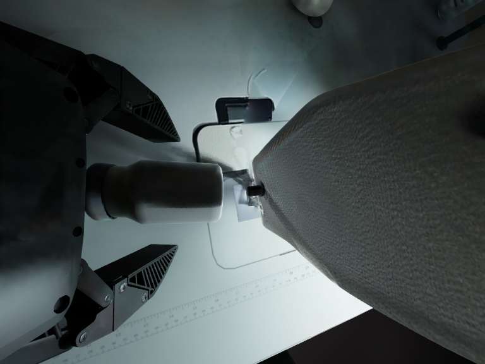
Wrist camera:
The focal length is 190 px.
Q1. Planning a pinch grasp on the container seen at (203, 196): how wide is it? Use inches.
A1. 2 inches.

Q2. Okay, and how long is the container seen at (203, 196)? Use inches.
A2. 4 inches.

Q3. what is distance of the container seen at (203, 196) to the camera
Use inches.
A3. 6 inches.

